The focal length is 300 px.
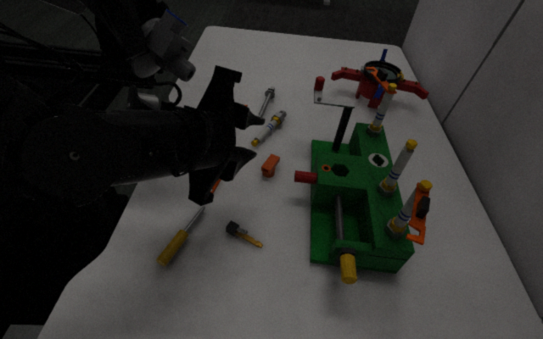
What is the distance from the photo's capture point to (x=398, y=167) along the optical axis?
0.38 m

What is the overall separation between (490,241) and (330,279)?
26.7cm

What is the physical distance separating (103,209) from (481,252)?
1.06 metres

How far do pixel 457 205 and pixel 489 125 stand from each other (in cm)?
15.0

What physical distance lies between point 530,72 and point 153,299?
1.998 feet

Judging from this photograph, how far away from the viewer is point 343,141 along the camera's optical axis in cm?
59.0

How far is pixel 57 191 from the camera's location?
165 mm

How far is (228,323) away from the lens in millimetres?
350

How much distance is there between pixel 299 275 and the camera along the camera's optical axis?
39.7 centimetres

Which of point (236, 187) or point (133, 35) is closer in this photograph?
point (133, 35)

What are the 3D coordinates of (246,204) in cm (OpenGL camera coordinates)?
(-3.9, -5.5, -46.8)

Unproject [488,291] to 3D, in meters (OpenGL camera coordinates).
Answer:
(0.291, -0.164, -0.402)

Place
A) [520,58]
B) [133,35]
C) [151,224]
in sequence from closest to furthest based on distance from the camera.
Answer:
[133,35], [151,224], [520,58]

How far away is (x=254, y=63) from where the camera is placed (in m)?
0.78

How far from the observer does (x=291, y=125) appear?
2.010 feet

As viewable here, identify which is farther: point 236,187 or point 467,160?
point 467,160

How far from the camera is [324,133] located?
0.60 m

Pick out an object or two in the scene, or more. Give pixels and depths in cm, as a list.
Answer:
- black block (241, 232): 41.6 cm
- white striped cylinder (277, 122): 59.3 cm
- red cylinder (307, 177): 44.3 cm
